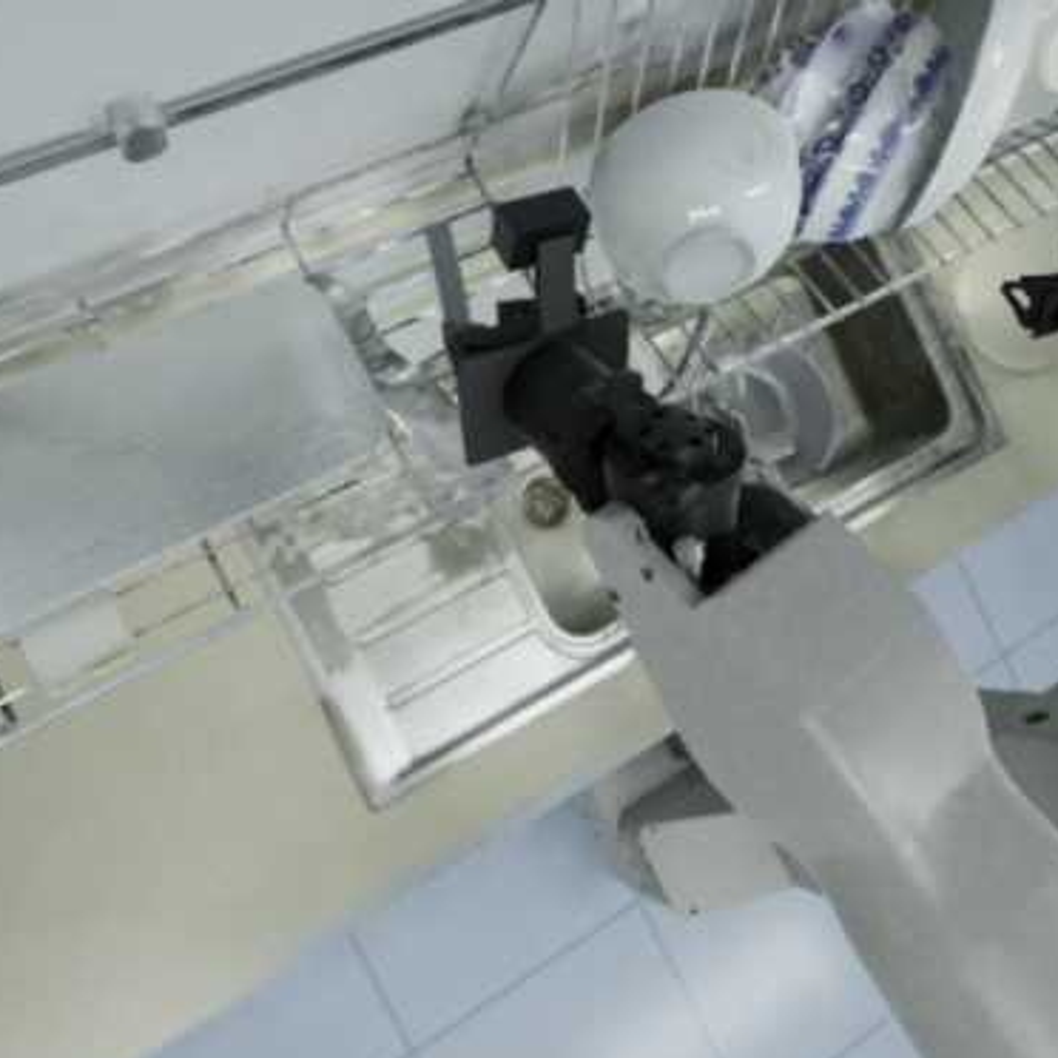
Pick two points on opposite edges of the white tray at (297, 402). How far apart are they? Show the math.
Real size ≈ 11.9 cm
Edges: (86, 358), (177, 548)
Size in the image = √((177 - 86)² + (548 - 358)²) = 211 px
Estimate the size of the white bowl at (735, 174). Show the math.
Real size ≈ 12.5 cm
Edges: (695, 91), (695, 304)
Size in the image = 304 - 91 = 213 px
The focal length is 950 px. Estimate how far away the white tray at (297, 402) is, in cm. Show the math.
Distance = focal length · real size / size in the image = 950 · 11.9 / 211 = 53.6 cm
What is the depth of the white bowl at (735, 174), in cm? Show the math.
Distance = focal length · real size / size in the image = 950 · 12.5 / 213 = 55.8 cm
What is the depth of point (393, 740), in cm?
126.1
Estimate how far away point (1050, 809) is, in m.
1.011
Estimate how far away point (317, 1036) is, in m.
1.992
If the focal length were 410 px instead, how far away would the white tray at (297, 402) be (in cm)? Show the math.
Distance = focal length · real size / size in the image = 410 · 11.9 / 211 = 23.1 cm
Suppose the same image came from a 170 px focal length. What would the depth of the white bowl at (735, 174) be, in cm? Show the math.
Distance = focal length · real size / size in the image = 170 · 12.5 / 213 = 10.0 cm
